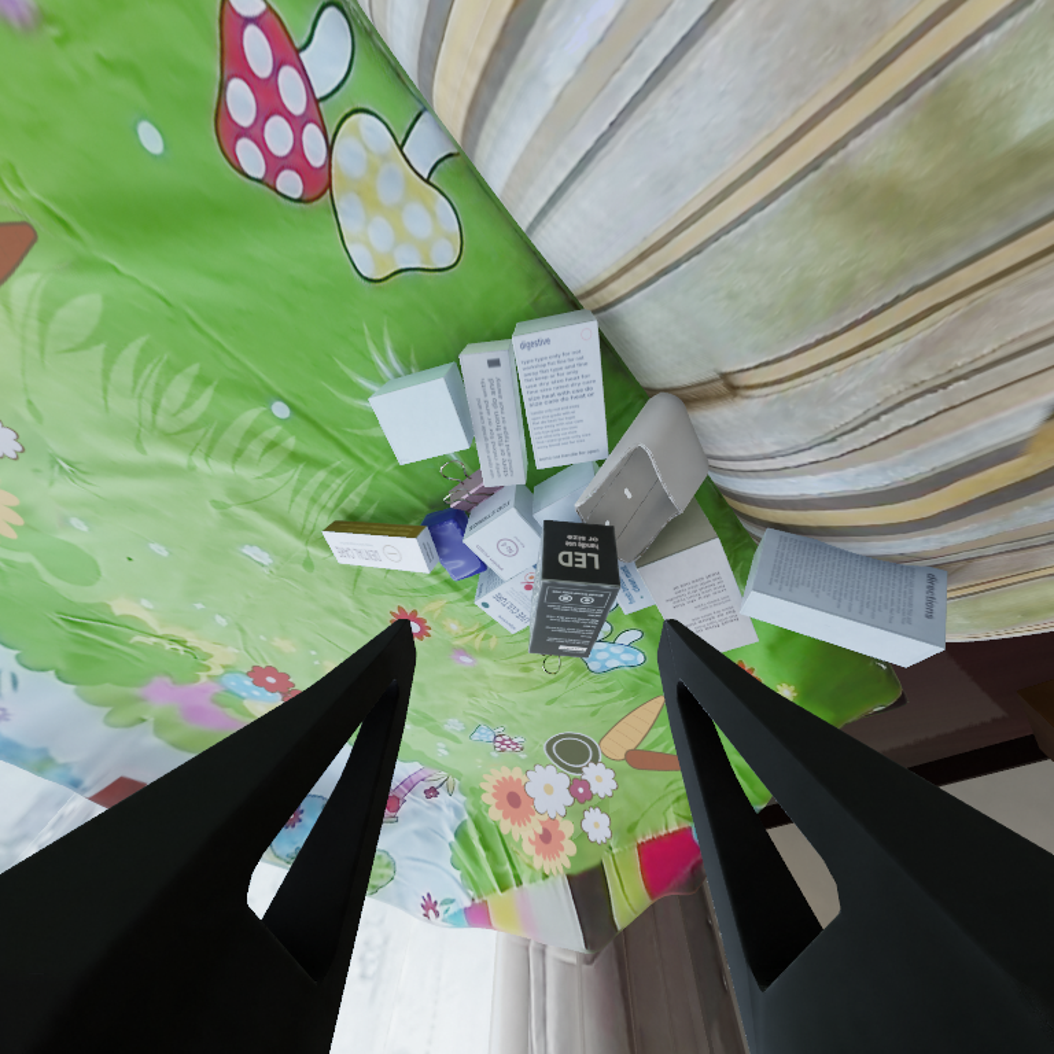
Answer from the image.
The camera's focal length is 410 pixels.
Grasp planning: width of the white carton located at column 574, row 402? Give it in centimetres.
Roughly 3.8 cm
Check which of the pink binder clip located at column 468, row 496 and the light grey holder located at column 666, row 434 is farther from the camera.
The pink binder clip
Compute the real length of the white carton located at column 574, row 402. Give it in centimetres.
Roughly 7.2 cm
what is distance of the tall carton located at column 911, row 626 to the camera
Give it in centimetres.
Roughly 19.5 cm
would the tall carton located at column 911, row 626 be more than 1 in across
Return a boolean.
True
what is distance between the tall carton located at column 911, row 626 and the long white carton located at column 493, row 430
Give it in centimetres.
Roughly 22.5 cm
